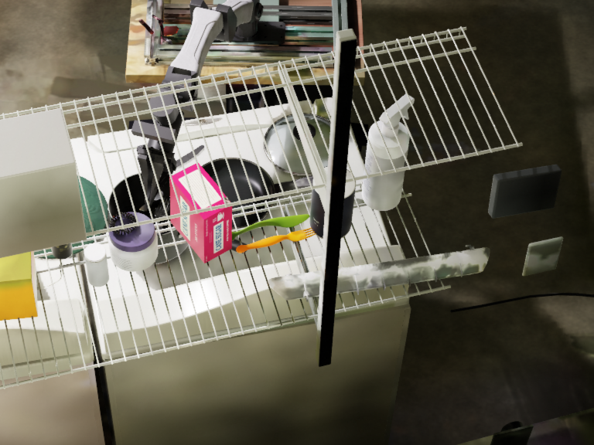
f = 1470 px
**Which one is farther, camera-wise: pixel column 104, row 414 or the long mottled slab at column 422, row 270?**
Pixel column 104, row 414.

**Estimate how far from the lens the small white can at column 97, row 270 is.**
Around 2.80 m.

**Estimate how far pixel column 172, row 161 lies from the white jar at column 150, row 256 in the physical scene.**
Around 0.35 m.

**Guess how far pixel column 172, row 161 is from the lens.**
Around 3.13 m.

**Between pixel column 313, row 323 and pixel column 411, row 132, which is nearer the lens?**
Pixel column 313, row 323.

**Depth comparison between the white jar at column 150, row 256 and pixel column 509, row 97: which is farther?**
Pixel column 509, row 97.

